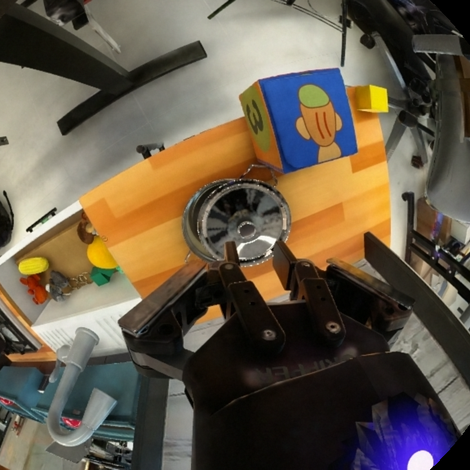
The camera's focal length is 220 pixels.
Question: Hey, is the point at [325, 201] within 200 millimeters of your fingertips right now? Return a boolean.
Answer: True

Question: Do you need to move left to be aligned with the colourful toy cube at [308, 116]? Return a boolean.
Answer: False

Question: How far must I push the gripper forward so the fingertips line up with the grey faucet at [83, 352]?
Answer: Around 5.2 centimeters forward.

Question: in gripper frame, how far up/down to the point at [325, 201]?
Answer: Move the gripper 2.1 centimeters up.

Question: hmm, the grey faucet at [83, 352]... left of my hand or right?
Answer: Should be left.

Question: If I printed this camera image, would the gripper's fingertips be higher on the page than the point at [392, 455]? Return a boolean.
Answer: True.

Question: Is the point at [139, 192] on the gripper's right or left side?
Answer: It's left for the point at [139, 192].

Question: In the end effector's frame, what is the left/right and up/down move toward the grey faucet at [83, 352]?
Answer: Shift 25.1 centimeters left and 22.6 centimeters down.

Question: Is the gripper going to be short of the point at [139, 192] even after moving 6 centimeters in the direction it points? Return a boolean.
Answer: True

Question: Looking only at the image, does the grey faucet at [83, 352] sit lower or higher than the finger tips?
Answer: In the image, the grey faucet at [83, 352] appears lower than the finger tips.

